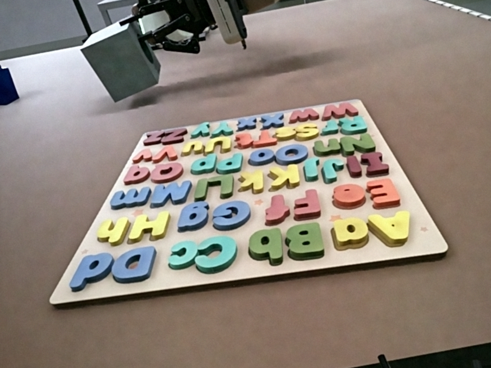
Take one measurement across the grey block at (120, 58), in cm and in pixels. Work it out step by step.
Real size ≈ 11.3 cm
Opposite edges: (104, 28), (139, 91)
Apparent size = √((139 − 104)² + (91 − 28)²) = 72 px
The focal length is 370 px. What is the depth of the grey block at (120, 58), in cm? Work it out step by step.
Depth = focal length × real size / apparent size = 370 × 11.3 / 72 = 58.1 cm
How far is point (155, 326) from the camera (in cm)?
25.3
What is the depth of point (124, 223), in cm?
33.5
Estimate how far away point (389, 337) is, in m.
0.221
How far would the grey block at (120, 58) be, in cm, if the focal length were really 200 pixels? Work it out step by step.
Depth = focal length × real size / apparent size = 200 × 11.3 / 72 = 31.4 cm
